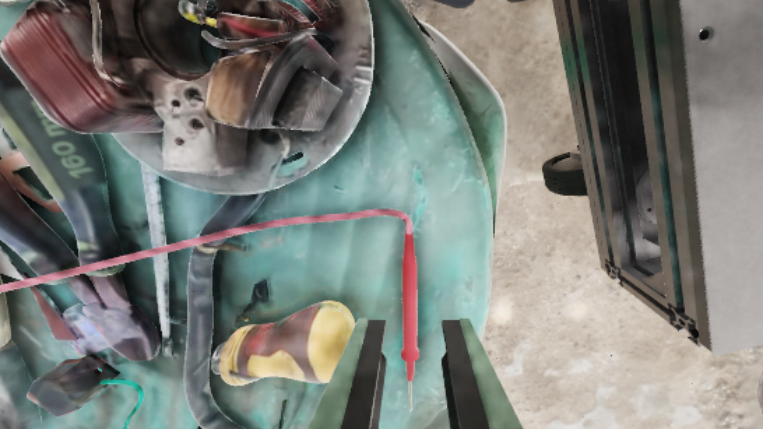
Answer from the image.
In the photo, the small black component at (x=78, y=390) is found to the left of the gripper.
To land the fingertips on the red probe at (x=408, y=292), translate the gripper zero centimetres to the left, one centimetre up and two centimetres forward.
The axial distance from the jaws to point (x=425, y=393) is four centimetres.
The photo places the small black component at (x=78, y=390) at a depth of fourteen centimetres.
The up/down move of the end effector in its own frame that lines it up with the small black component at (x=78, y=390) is five centimetres down.
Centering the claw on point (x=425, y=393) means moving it one centimetre to the right and six centimetres down.
